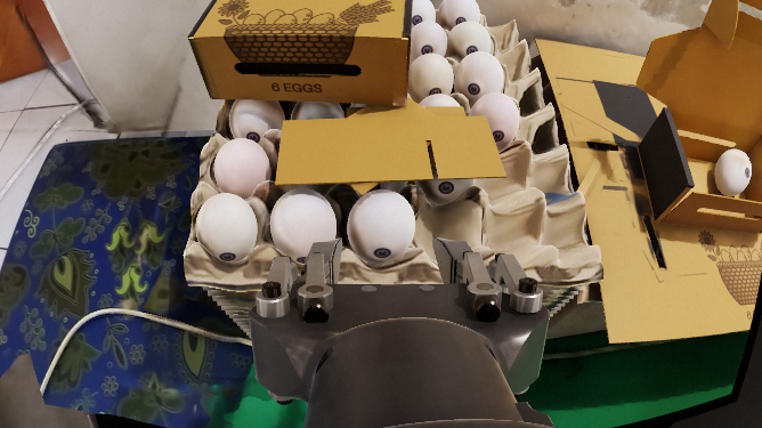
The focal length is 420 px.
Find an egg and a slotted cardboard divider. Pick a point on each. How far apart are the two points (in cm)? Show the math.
Egg: pixel (380, 225), depth ~ 25.0 cm
Slotted cardboard divider: pixel (406, 142), depth ~ 27.6 cm
Offset across the image ~ 5.4 cm
Depth offset = 27.6 - 25.0 = 2.6 cm
Total distance = sqrt(offset across the image**2 + depth offset**2) = sqrt(5.4**2 + 2.6**2) = 6.0 cm
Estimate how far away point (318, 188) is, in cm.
28.5
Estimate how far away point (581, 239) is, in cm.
30.3
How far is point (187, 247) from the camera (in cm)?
25.6
